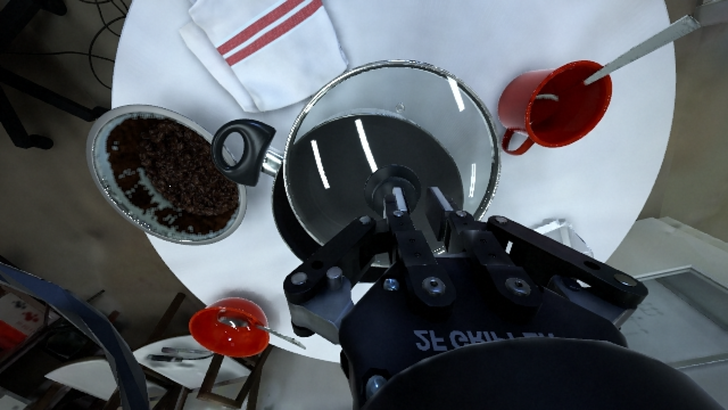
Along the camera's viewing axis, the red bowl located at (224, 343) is 21.2in out.
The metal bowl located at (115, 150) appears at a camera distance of 12.4in.
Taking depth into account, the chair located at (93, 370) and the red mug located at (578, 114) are 84.0in apart.
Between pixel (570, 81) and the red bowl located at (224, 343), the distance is 30.9in.
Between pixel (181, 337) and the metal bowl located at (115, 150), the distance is 44.9in.
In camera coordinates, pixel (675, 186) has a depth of 46.9in.
